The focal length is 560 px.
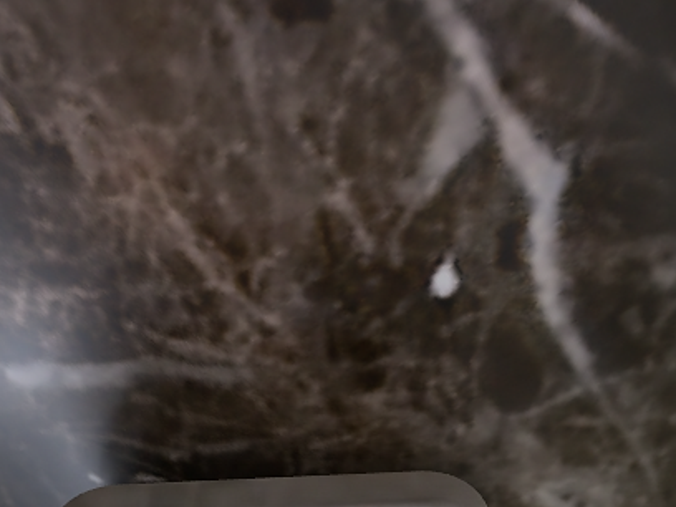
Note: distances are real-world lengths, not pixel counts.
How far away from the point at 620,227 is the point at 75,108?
0.287ft

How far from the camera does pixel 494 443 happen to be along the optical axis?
0.114m

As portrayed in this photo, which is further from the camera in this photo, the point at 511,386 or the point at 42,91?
the point at 511,386

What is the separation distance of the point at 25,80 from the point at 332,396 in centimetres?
7.2

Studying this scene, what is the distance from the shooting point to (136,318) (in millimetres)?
90

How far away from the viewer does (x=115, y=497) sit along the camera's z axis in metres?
0.083

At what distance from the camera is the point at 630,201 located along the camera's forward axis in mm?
97

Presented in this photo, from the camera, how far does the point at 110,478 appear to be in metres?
0.103

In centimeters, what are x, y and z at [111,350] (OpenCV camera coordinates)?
(-3.8, 1.6, 9.2)

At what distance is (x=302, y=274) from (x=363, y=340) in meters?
0.017

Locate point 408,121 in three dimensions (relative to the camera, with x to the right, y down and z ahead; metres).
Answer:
(0.010, -0.020, 0.085)

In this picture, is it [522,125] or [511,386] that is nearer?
[522,125]

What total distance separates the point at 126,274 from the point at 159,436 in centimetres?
3.3

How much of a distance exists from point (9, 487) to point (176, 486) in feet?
0.130

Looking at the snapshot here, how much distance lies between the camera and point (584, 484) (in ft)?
0.399

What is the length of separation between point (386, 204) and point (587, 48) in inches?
1.41

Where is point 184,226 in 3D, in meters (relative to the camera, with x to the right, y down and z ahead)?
(-0.024, -0.004, 0.085)

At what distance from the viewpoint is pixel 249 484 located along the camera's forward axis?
0.088 m

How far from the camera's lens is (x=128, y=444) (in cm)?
10.0

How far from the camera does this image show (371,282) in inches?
3.74
